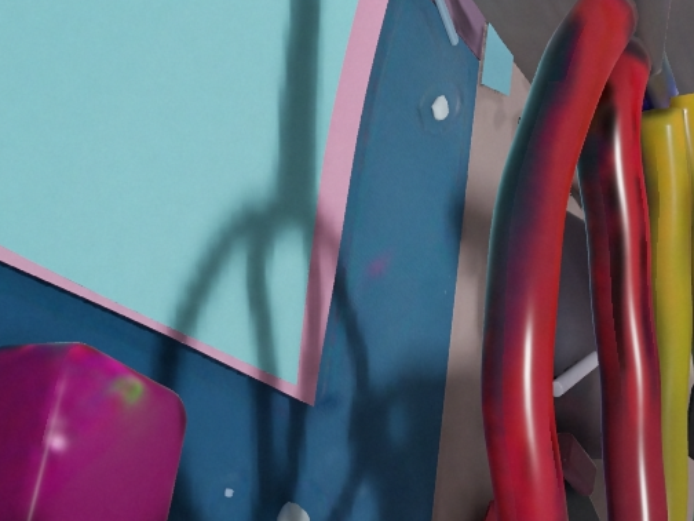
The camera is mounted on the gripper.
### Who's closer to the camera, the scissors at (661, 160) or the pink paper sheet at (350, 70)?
scissors

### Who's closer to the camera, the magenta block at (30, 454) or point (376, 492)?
magenta block at (30, 454)

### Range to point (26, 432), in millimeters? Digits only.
227

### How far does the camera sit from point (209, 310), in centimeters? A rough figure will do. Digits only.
31

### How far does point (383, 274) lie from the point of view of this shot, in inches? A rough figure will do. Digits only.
16

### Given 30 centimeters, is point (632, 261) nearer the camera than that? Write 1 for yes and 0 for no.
1

